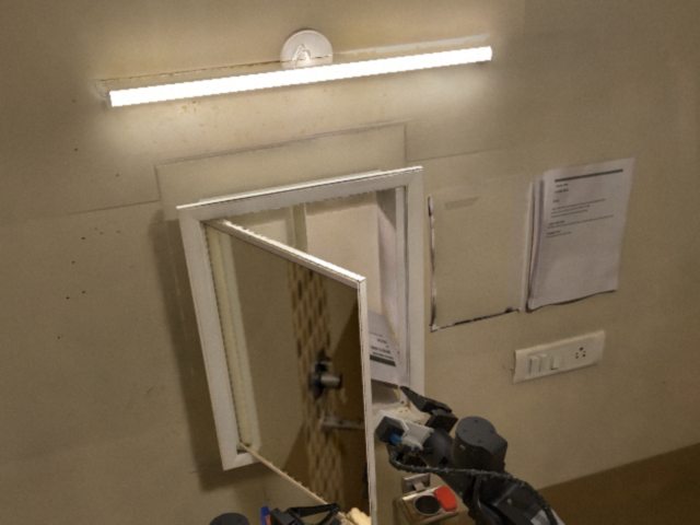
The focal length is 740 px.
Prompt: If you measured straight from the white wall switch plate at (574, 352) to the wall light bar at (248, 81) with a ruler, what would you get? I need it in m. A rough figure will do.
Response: The estimated distance from the wall light bar at (248, 81) to the white wall switch plate at (574, 352) is 0.9 m.

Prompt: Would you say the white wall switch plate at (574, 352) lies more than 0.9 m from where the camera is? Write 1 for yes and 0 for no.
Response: 1

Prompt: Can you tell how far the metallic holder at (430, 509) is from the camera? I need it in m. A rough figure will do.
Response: In camera coordinates, the metallic holder at (430, 509) has a depth of 1.6 m.

